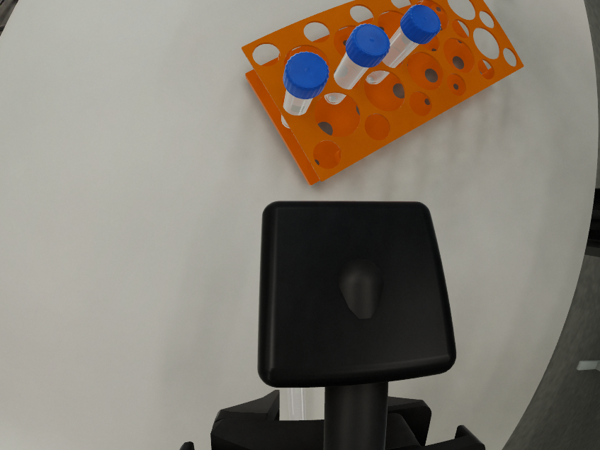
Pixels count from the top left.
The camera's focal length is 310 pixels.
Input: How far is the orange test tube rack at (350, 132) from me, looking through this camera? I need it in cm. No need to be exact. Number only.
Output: 23
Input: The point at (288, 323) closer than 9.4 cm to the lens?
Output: yes
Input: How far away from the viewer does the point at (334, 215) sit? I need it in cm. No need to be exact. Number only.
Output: 7
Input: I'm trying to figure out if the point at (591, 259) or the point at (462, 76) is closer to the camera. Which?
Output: point at (462, 76)
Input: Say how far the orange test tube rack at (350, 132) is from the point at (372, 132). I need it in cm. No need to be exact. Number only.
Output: 2
